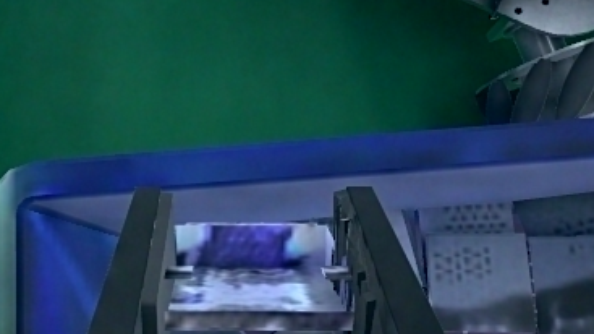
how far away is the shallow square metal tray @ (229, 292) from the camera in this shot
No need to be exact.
~7 in.
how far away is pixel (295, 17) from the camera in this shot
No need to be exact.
~37 in.
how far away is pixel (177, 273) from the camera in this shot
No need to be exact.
~6 in.
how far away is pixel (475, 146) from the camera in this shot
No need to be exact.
~9 in.
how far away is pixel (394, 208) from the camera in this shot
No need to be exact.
~13 in.
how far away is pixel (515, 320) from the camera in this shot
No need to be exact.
~12 in.
